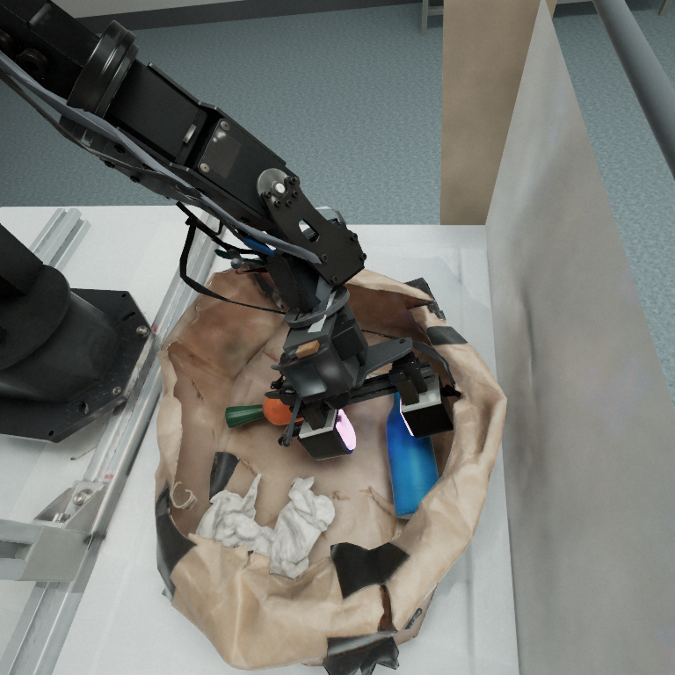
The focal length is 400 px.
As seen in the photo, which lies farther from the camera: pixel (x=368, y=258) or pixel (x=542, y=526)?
pixel (x=368, y=258)
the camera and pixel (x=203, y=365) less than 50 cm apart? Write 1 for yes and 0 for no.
1
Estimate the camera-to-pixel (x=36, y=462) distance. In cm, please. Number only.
36.1
